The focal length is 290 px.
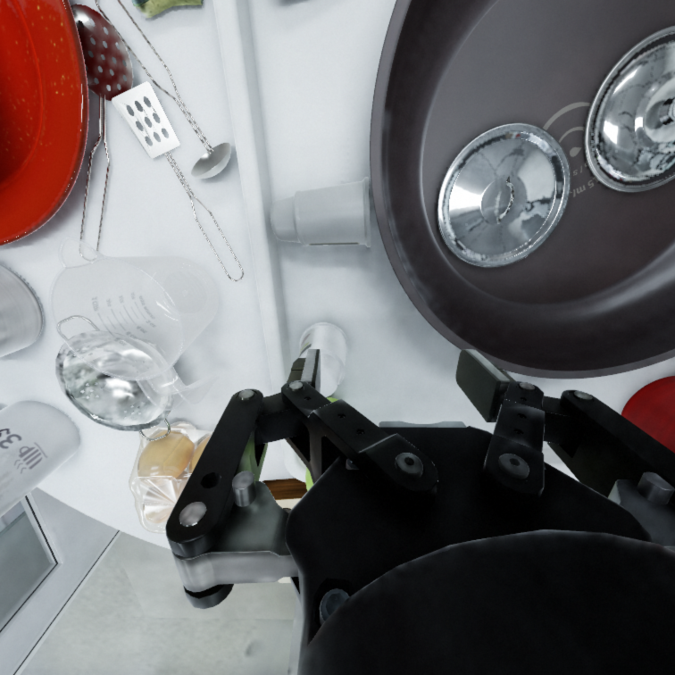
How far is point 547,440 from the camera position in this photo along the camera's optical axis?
0.11 meters

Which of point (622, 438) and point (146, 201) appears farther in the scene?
point (146, 201)

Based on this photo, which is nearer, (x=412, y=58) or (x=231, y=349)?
(x=412, y=58)

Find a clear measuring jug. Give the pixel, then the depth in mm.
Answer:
(93, 314), 205 mm

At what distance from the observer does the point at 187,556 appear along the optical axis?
0.06m

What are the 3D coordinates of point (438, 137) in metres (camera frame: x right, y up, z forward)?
(0.073, 0.144, 0.206)

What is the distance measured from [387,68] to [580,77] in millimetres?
148

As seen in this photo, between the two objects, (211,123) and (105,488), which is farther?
(105,488)

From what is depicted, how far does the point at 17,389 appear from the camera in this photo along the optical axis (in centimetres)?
29.9

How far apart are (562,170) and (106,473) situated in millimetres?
543

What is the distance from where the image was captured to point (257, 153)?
0.646 ft

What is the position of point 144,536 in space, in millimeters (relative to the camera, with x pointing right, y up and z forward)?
(-260, -267, 382)

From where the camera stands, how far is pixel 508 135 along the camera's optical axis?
20.2cm

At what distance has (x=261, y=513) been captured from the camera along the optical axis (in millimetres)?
72

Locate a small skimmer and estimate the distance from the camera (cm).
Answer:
[84, 33], 18.6 cm

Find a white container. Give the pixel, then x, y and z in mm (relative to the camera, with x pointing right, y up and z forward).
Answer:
(321, 338), at (-13, -1, 234)

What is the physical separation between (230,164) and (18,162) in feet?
0.54

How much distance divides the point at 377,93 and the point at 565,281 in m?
0.21

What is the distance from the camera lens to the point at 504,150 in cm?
20.6

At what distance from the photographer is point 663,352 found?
0.21 m
